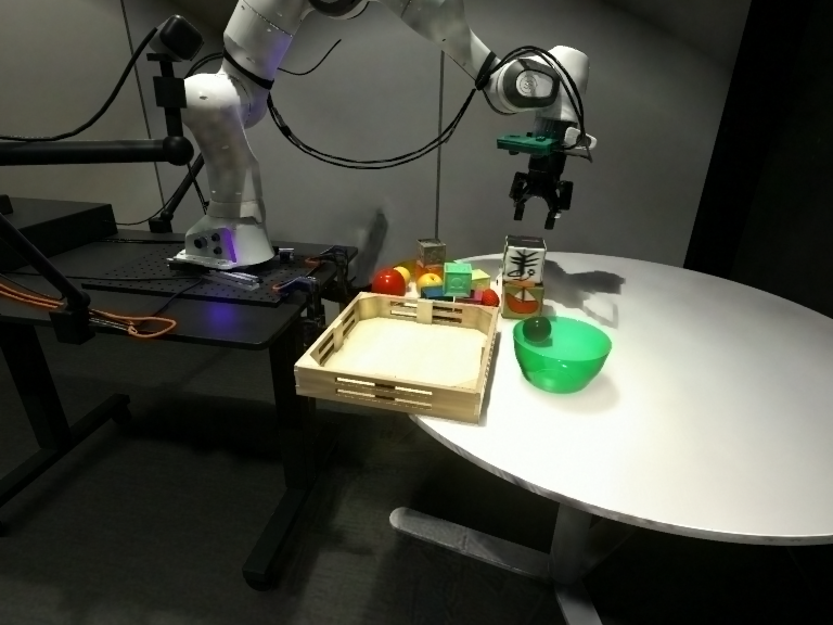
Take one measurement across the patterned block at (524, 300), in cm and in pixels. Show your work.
Real size ≈ 8.4 cm
Edge pixels: (501, 299), (543, 301)
Size in the image = √((543 - 501)² + (301 - 299)²) = 42 px
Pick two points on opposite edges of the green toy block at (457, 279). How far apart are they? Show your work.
Real size ≈ 7.1 cm
Edge pixels: (457, 263), (457, 297)
Size in the image = 297 - 263 = 34 px
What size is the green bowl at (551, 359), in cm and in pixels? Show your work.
Real size ≈ 13.6 cm
Edge pixels: (515, 354), (608, 354)
Size in the image = 608 - 515 = 93 px
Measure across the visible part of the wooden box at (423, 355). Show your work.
Real size ≈ 28.5 cm
Edge pixels: (318, 338), (489, 366)
Size in the image = √((489 - 318)² + (366 - 338)²) = 173 px
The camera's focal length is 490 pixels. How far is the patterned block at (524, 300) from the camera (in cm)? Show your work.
Distance = focal length · real size / size in the image = 490 · 8.4 / 42 = 98.0 cm
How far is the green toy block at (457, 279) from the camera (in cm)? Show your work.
Distance = focal length · real size / size in the image = 490 · 7.1 / 34 = 102.3 cm
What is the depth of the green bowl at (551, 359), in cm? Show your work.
Distance = focal length · real size / size in the image = 490 · 13.6 / 93 = 71.7 cm
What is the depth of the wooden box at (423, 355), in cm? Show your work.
Distance = focal length · real size / size in the image = 490 · 28.5 / 173 = 80.7 cm
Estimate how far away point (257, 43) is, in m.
0.91
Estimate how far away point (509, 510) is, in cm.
149.3
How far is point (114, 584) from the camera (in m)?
1.25
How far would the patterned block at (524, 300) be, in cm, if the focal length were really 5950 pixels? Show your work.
Distance = focal length · real size / size in the image = 5950 · 8.4 / 42 = 1190.0 cm
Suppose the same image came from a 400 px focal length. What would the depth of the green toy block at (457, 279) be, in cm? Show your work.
Distance = focal length · real size / size in the image = 400 · 7.1 / 34 = 83.5 cm
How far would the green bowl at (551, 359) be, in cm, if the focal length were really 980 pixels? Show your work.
Distance = focal length · real size / size in the image = 980 · 13.6 / 93 = 143.3 cm
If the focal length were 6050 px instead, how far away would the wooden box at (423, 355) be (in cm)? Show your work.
Distance = focal length · real size / size in the image = 6050 · 28.5 / 173 = 996.7 cm
